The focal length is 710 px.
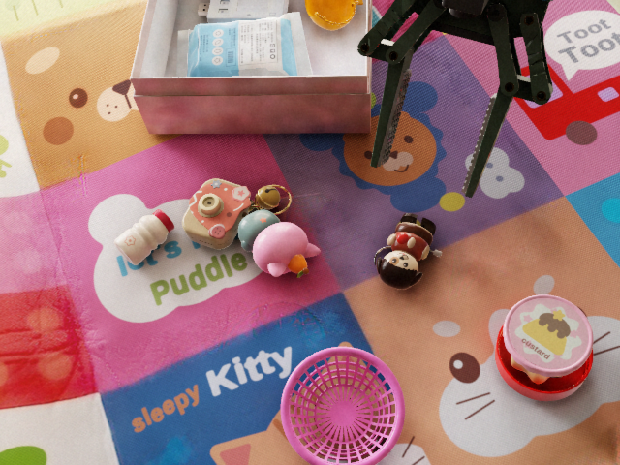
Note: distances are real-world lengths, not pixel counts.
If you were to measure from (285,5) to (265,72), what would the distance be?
11.0 centimetres

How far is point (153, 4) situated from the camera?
637 mm

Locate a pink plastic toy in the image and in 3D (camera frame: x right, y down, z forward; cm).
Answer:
(337, 412), at (1.9, 12.6, 49.8)

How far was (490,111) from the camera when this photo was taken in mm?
460

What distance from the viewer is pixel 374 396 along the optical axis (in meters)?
0.50

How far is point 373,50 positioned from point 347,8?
0.767 ft

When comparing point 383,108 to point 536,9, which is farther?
point 383,108

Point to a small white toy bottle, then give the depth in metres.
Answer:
(140, 238), 0.558 metres

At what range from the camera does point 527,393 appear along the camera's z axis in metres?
0.49

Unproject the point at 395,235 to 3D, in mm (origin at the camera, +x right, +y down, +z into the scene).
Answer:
(66, 3, 547)

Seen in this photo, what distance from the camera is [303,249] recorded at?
1.779 feet

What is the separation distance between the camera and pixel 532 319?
0.48 metres

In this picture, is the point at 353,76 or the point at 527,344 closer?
the point at 527,344

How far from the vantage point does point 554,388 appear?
0.49m

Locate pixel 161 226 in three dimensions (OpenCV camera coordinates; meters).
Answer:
(-0.118, -0.005, 0.566)

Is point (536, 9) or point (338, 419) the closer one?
point (536, 9)

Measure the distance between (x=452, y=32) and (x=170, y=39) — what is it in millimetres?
333

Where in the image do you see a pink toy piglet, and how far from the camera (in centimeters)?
(278, 249), 53.0 centimeters

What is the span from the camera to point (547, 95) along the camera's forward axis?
0.44 m

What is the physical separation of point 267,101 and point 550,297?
0.27 m

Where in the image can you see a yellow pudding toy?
[538,321]
